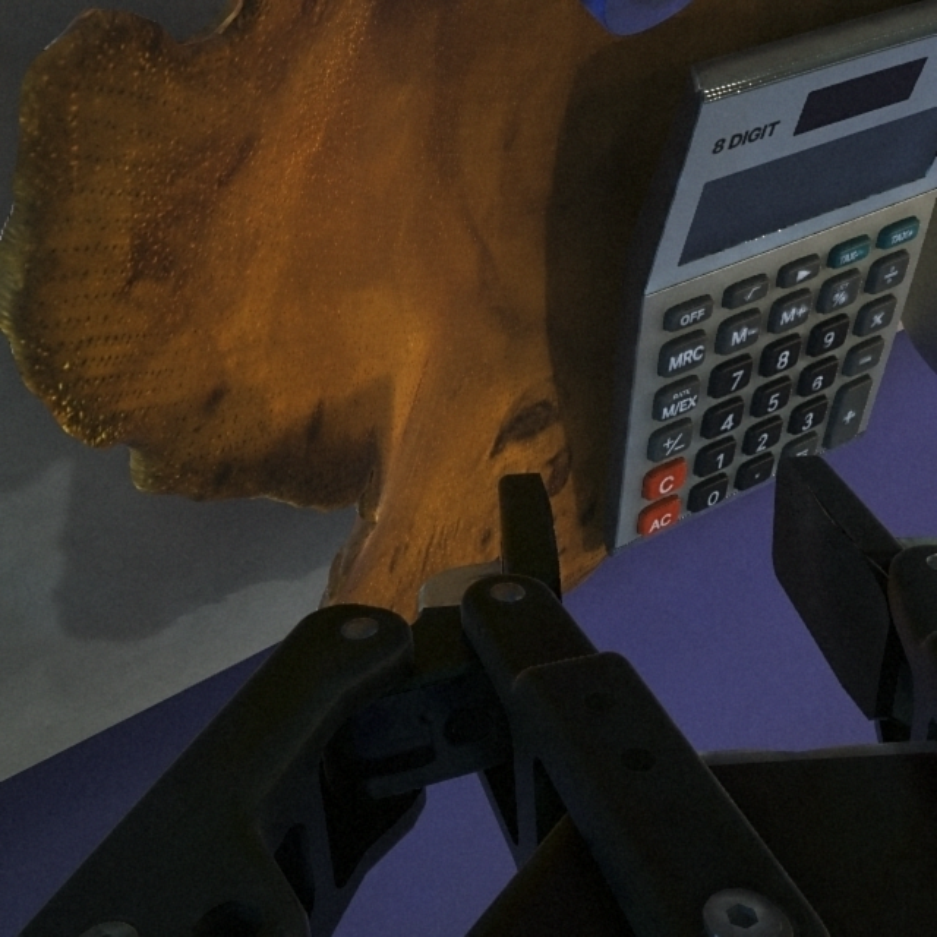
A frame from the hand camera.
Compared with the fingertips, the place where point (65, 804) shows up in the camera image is lower.
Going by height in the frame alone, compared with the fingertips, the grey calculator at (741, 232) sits higher.
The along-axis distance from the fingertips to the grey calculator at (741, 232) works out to 0.08 meters.
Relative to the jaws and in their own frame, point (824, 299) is 0.06 meters to the right, 0.01 meters up and 0.11 meters forward.
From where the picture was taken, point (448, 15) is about 0.15 meters away.
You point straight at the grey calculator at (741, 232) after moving 0.03 meters to the right and 0.03 meters up.
